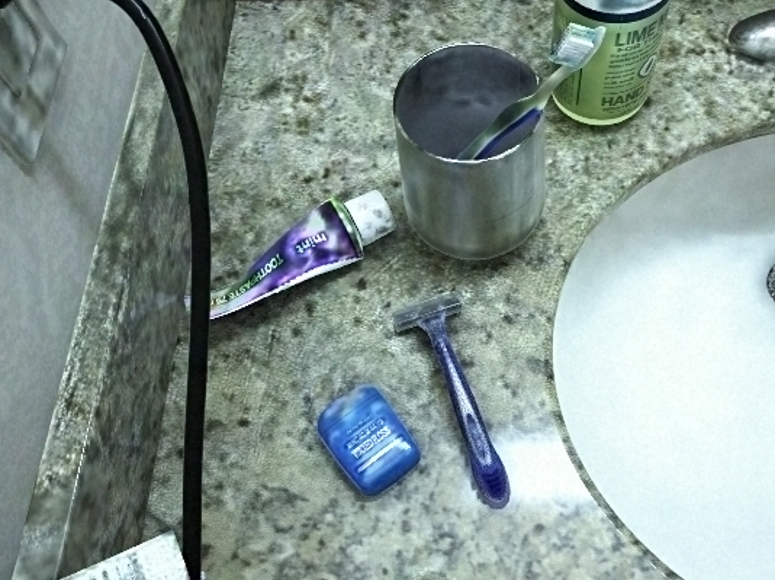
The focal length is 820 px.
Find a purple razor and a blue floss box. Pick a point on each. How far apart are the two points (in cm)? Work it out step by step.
Purple razor: at (499, 489), depth ~ 44.0 cm
Blue floss box: at (372, 438), depth ~ 44.5 cm
Offset in the image plane ~ 7.4 cm
Depth offset = 44.5 - 44.0 = 0.5 cm
Total distance = sqrt(offset in the image plane**2 + depth offset**2) = sqrt(7.4**2 + 0.5**2) = 7.4 cm
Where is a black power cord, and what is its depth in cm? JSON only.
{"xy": [192, 139], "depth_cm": 32.6}
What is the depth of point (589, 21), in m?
0.462
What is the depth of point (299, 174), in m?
0.543
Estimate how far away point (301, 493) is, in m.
0.453
